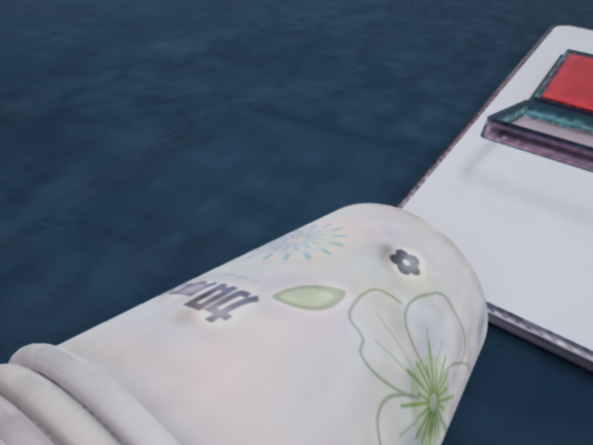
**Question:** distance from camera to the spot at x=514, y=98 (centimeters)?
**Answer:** 26.6 cm

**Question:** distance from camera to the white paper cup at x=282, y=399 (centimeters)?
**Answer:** 6.6 cm

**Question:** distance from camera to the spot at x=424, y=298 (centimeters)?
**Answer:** 9.5 cm

